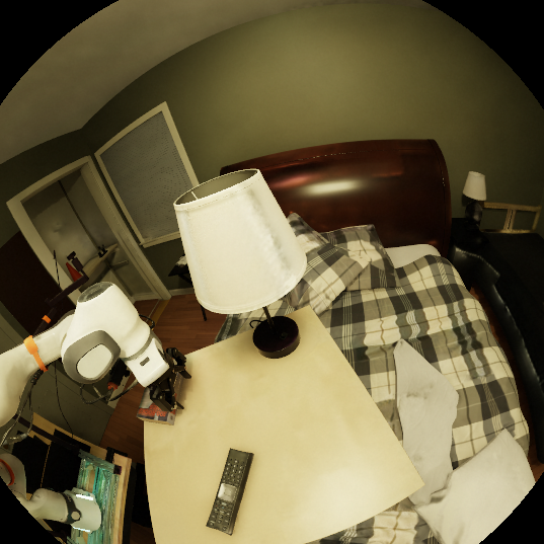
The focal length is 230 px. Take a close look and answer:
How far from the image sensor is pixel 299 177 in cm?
141.6

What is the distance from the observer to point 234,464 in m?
0.307

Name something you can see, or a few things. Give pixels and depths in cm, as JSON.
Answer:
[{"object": "white cloth", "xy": [429, 418], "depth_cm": 55.5}, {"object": "black remote control", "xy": [226, 488], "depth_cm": 26.7}, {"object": "table lamp", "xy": [239, 242], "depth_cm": 30.2}]

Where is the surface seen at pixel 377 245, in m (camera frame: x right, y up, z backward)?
(0.619, 0.163, -1.230)

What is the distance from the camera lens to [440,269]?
3.340 feet

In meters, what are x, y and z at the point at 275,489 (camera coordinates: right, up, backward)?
(0.007, -0.392, -0.273)

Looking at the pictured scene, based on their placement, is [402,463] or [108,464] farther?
[108,464]

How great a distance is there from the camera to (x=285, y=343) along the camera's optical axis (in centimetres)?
52.1

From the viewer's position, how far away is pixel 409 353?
80.4 cm

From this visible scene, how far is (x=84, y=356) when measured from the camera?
24.5 centimetres

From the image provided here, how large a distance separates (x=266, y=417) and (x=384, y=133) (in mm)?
1810

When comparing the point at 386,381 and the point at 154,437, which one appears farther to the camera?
the point at 386,381

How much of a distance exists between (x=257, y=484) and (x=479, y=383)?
2.947 feet

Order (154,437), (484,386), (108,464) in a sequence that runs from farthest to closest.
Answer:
1. (484,386)
2. (108,464)
3. (154,437)

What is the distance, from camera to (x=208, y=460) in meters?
0.340

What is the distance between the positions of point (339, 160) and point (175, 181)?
1.396m

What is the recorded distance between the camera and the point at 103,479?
0.412 m

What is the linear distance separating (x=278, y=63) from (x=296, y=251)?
161.1 centimetres
